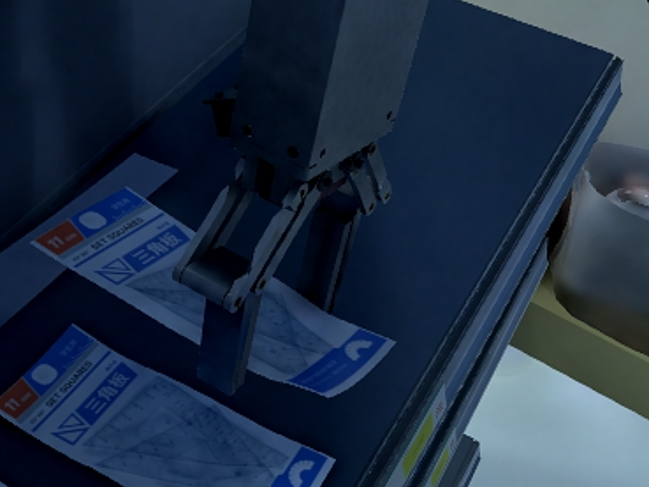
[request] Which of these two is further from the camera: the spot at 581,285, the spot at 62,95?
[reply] the spot at 581,285
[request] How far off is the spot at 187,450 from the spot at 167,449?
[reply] roughly 11 mm
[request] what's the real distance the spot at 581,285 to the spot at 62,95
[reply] roughly 1404 mm
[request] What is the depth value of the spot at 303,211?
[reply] roughly 410 mm
